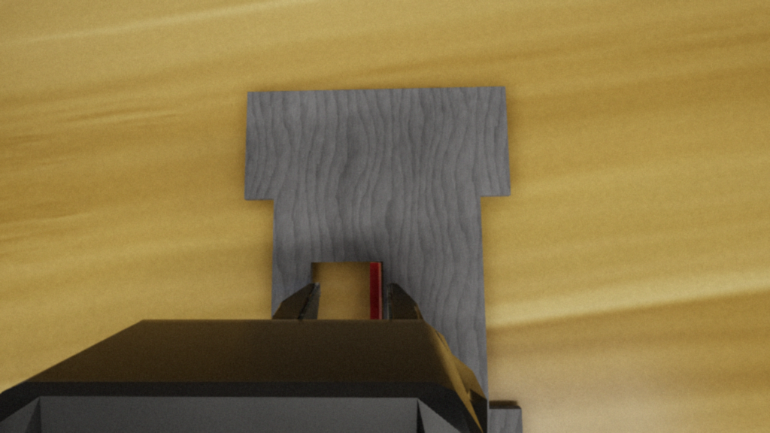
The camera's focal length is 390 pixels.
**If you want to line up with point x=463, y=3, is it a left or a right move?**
Right

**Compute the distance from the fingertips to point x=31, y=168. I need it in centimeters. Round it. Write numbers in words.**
Seventeen centimetres

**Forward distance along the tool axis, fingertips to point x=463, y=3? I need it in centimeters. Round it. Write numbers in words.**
Eleven centimetres

